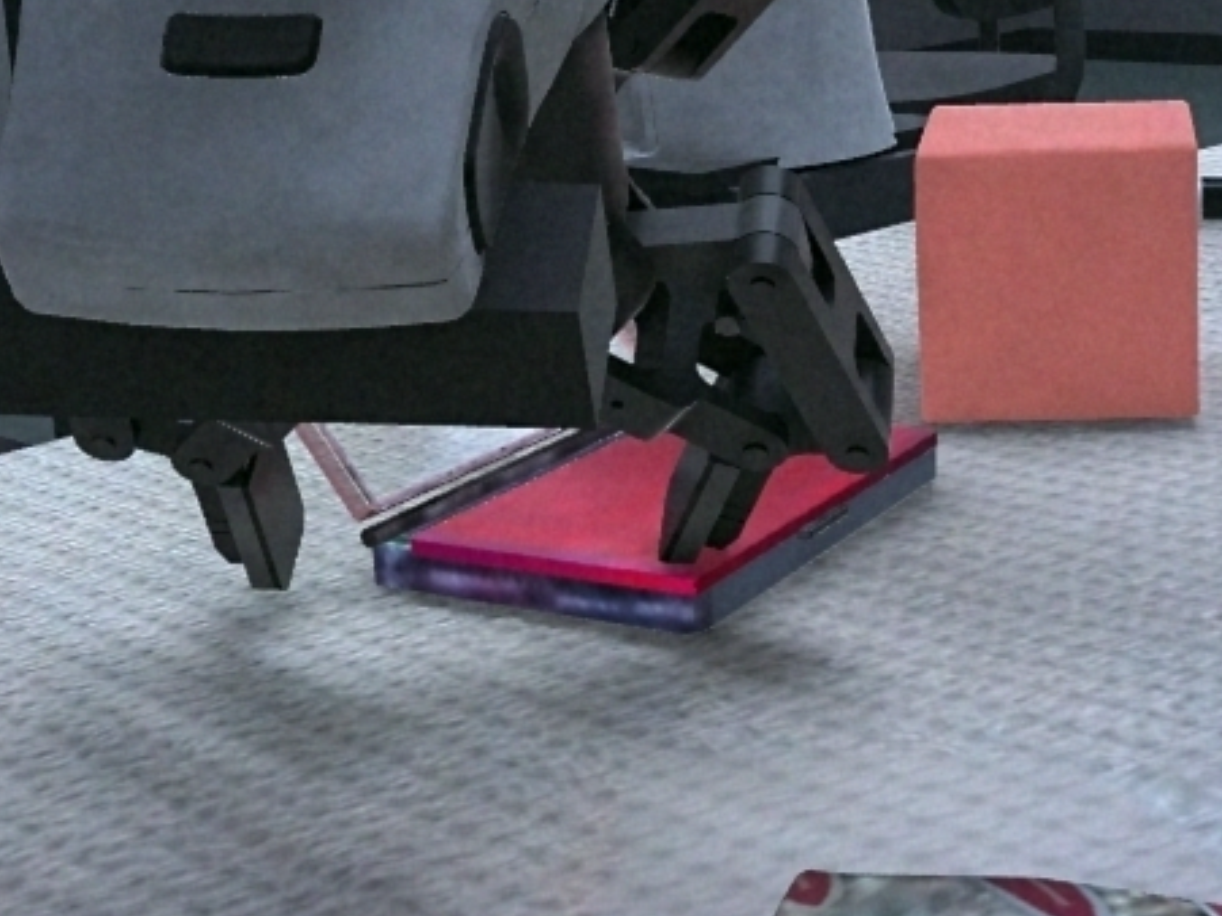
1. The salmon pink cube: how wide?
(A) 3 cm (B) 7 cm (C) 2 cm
(B)
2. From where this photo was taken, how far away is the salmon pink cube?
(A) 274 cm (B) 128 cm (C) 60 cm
(C)
